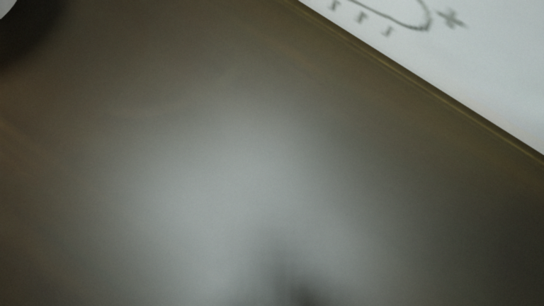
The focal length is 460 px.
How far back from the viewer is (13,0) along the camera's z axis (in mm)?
241

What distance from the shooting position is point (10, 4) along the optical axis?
241 mm

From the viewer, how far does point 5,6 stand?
236mm
